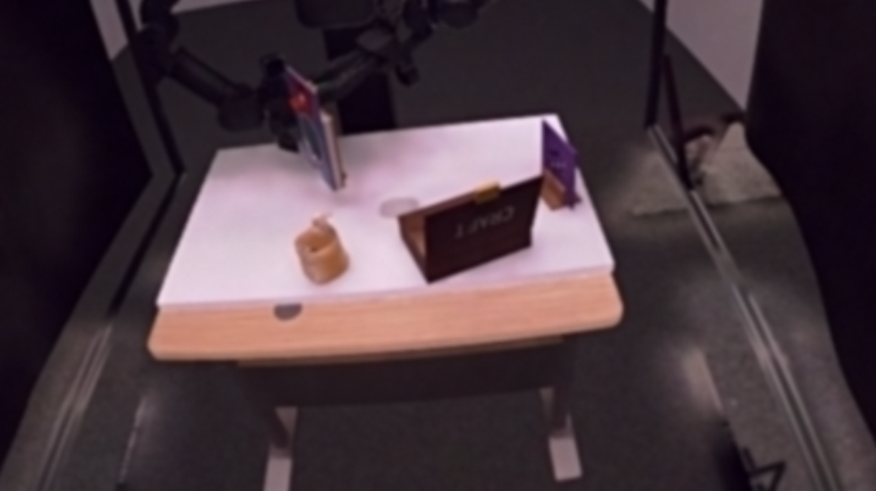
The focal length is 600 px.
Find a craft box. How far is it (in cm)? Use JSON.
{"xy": [446, 246], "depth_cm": 92.2}
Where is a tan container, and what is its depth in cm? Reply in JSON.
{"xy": [320, 262], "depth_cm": 96.2}
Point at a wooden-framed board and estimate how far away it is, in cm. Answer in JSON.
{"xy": [304, 89], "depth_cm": 103.4}
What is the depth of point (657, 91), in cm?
232.0
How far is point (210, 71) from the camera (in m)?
1.310
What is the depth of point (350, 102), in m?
1.595
